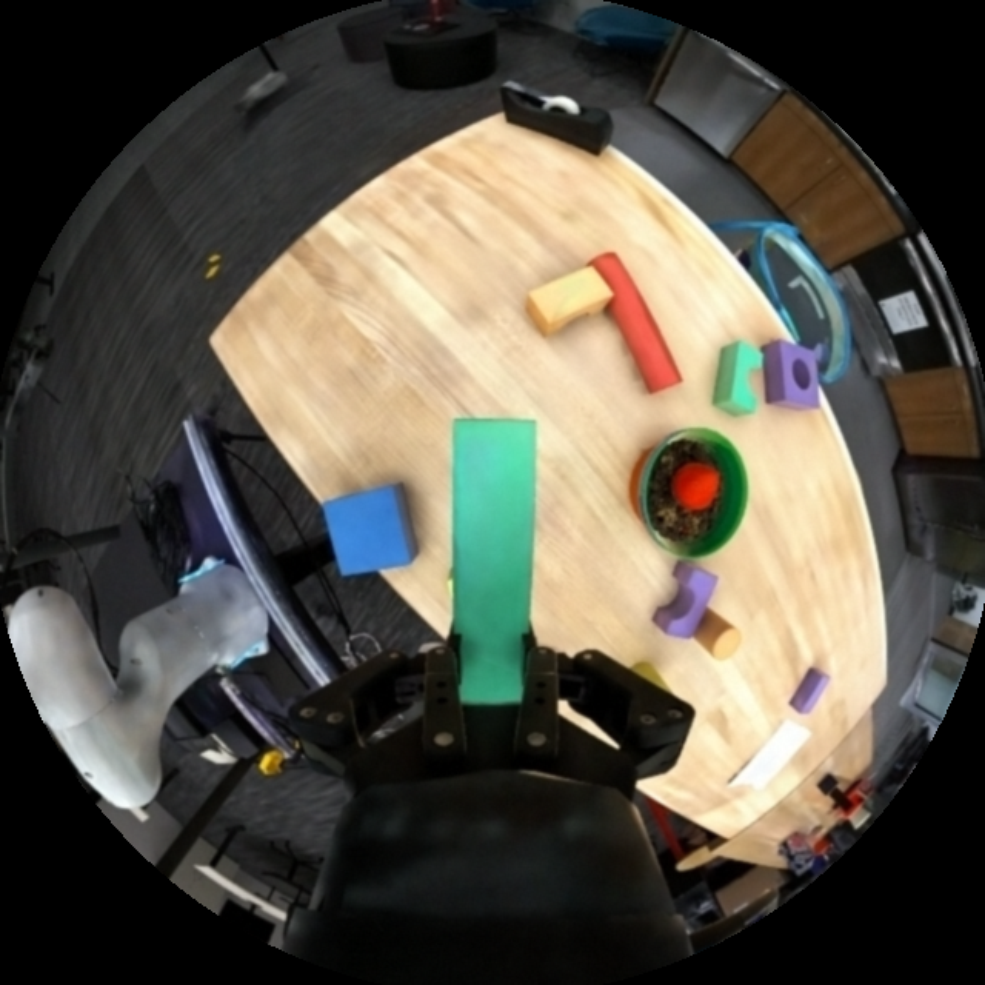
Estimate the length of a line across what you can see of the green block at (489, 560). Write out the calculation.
True size ≈ 3.6 cm
Opposite edges: (452, 560), (532, 560)
Size in pixels = 532 - 452 = 80 px
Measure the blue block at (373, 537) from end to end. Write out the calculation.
True size ≈ 7.5 cm
Opposite edges: (362, 490), (381, 569)
Size in pixels = sqrt((381 - 362)^2 + (569 - 490)^2) = 81 px
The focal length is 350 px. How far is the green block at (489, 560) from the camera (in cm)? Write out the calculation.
Depth = focal length * true size / size in pixels = 350 * 3.6 / 80 = 15.8 cm
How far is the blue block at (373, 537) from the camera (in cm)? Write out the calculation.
Depth = focal length * true size / size in pixels = 350 * 7.5 / 81 = 32.4 cm
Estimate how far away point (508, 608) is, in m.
0.155
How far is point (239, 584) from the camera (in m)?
0.421
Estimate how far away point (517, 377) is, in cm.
32.9
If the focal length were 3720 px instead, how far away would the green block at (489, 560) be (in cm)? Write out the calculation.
Depth = focal length * true size / size in pixels = 3720 * 3.6 / 80 = 167.4 cm
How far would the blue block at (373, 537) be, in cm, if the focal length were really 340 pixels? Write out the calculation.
Depth = focal length * true size / size in pixels = 340 * 7.5 / 81 = 31.5 cm
